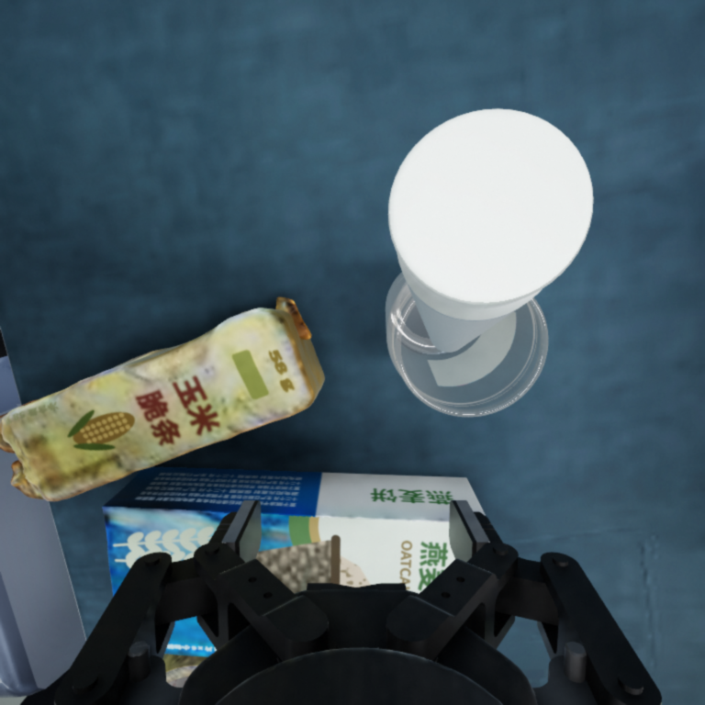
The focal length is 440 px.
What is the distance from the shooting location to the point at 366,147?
242 mm

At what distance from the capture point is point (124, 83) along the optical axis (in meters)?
0.243

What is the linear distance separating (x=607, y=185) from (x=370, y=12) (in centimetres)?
15.5

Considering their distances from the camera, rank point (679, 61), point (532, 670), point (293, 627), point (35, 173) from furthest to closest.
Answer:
1. point (532, 670)
2. point (35, 173)
3. point (679, 61)
4. point (293, 627)

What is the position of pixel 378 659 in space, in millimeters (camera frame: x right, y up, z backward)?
(5, -54, -77)

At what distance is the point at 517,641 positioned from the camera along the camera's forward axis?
11.95 inches

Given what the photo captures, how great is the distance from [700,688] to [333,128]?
437 mm

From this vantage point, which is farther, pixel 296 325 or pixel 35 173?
pixel 35 173

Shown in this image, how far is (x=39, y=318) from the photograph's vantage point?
10.87 inches

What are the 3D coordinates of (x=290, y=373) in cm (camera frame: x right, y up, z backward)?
(-3.1, -1.0, -22.0)

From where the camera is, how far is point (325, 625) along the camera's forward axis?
0.356ft

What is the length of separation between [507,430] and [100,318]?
0.858 feet

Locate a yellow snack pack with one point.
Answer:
(261, 374)

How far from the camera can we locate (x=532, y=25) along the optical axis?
0.734 ft

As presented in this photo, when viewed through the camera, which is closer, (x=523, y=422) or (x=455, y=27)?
(x=455, y=27)

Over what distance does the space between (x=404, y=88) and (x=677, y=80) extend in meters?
0.139

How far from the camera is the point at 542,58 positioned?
227mm

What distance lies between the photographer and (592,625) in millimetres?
119
